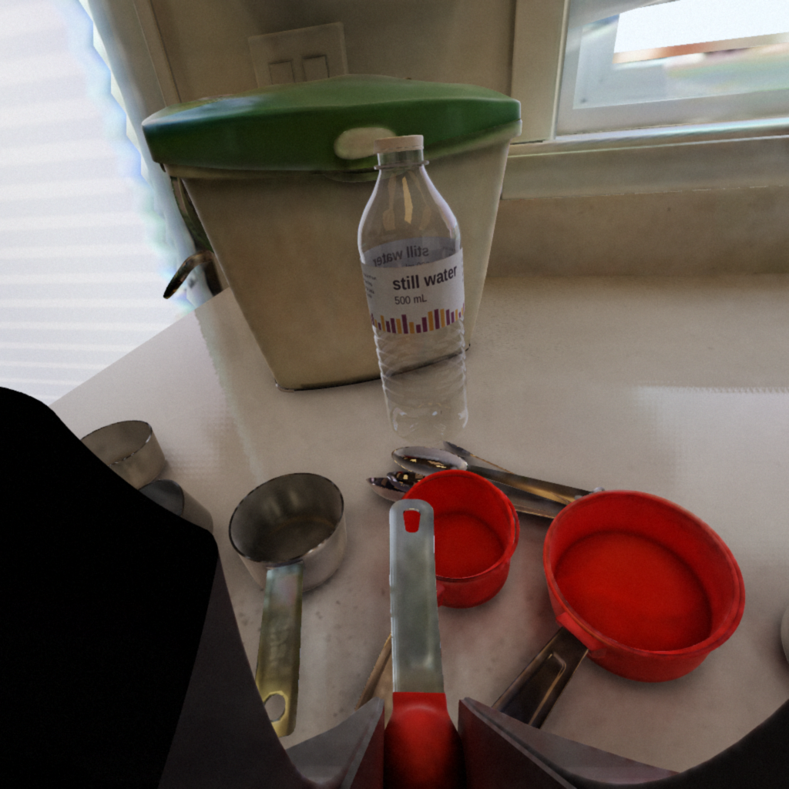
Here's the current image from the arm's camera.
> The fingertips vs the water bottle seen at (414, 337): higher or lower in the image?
lower
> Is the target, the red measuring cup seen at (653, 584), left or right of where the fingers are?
right
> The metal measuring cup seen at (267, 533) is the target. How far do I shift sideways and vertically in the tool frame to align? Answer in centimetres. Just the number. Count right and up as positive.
-8.3, -4.2
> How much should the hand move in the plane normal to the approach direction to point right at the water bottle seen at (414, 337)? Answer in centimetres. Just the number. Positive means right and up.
0.7, 7.4
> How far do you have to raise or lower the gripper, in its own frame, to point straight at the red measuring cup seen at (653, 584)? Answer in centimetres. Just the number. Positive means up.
-3.6
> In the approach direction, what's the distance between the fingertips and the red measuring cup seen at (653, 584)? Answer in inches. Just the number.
3.7
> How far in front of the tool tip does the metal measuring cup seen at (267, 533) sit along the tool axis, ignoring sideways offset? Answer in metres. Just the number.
0.151
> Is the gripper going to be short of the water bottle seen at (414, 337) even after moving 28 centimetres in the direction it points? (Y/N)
N
